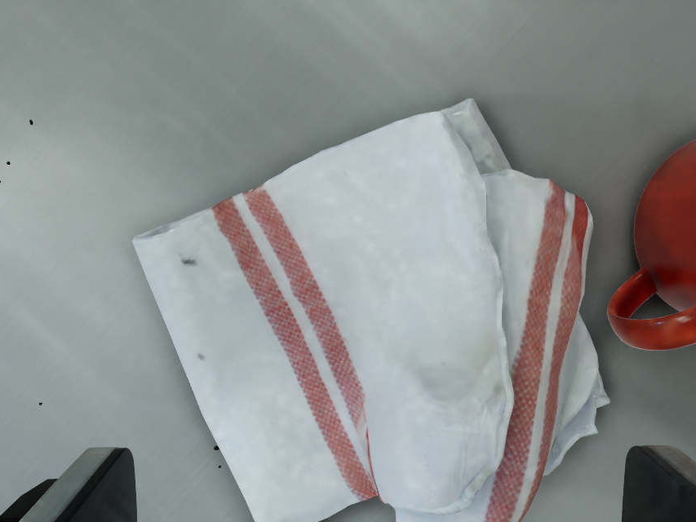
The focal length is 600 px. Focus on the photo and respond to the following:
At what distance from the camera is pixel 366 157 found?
0.703 feet

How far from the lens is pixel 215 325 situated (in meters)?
0.233

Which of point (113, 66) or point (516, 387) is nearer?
point (516, 387)

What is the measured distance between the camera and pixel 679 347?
7.91 inches

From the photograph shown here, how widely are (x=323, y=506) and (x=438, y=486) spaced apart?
7.2 centimetres

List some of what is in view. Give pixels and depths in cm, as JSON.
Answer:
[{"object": "tea towel", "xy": [413, 352], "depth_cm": 22.1}]

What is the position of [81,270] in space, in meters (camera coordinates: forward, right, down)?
(0.255, -0.114, 0.004)

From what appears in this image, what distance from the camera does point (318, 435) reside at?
25.3 centimetres

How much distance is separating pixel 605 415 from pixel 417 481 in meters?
0.106

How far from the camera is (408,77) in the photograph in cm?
24.6

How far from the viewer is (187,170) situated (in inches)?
9.85

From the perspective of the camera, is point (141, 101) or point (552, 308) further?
point (141, 101)

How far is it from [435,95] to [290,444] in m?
0.156

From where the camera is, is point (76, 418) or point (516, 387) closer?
point (516, 387)

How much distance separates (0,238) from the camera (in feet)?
0.830

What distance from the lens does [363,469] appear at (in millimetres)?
252

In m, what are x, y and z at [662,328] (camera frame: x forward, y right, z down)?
(0.201, 0.105, 0.022)

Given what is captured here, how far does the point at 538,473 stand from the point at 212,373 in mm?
128
